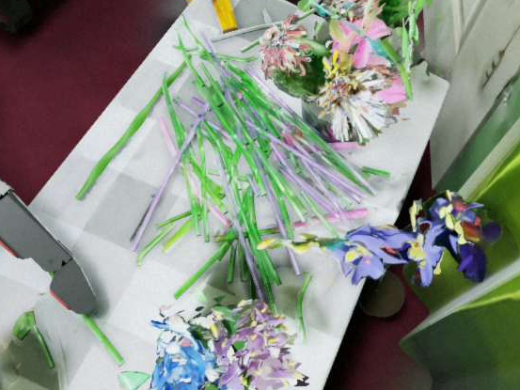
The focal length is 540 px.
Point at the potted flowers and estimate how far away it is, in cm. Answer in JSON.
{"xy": [340, 95], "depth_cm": 53.1}
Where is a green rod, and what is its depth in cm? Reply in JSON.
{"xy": [252, 85], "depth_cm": 71.1}
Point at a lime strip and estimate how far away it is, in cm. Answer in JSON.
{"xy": [181, 234], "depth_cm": 62.9}
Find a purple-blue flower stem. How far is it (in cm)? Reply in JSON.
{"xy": [373, 257], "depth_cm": 57.9}
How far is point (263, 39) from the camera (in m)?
0.596
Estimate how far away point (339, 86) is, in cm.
54.4
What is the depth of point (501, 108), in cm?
68.0
